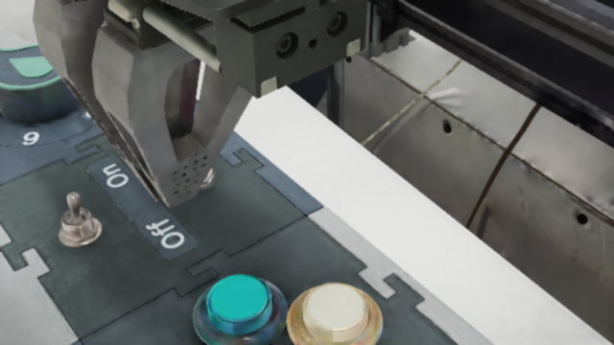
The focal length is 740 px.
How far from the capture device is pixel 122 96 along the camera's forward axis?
20.1 cm

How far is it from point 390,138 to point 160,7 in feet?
1.74

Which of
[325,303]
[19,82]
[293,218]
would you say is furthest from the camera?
[19,82]

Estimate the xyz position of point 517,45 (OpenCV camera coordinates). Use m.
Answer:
(0.148, -0.090, 0.522)

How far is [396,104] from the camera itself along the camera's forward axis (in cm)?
67.7

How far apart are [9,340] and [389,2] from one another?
412 mm

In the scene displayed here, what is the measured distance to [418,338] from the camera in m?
0.26

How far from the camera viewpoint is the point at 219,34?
163 millimetres

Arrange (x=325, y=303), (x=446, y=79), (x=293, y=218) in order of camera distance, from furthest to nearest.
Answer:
(x=446, y=79) > (x=293, y=218) > (x=325, y=303)

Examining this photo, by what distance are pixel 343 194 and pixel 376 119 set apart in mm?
283

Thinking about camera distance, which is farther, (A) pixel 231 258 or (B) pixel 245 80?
(A) pixel 231 258

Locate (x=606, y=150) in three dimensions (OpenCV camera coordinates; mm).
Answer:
(232, -17, 572)

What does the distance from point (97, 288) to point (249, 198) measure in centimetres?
7.3

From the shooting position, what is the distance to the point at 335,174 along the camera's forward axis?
1.501 feet

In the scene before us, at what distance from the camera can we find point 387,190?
445 mm

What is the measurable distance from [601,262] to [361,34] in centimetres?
42.6

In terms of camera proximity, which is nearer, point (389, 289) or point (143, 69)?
point (143, 69)

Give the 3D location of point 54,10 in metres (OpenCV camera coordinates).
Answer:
(-0.075, -0.048, 0.218)

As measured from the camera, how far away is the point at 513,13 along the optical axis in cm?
48.6

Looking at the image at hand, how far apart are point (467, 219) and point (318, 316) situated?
0.43m

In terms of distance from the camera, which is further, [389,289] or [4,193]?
[4,193]

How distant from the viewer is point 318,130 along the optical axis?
49.3 centimetres

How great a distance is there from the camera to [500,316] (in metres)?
0.37
